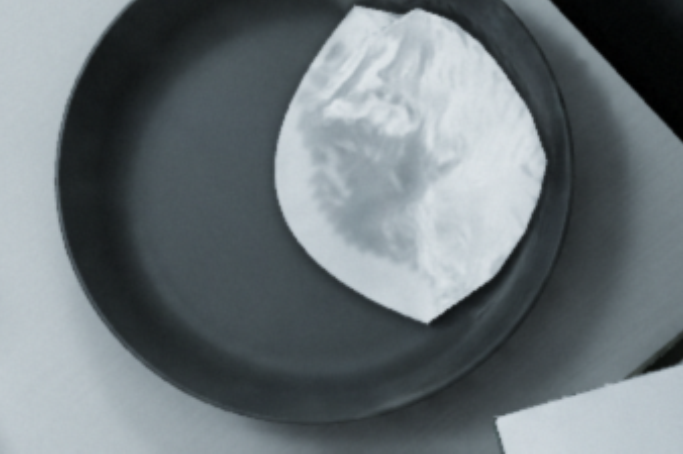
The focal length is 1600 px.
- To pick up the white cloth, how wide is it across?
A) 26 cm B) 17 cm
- B
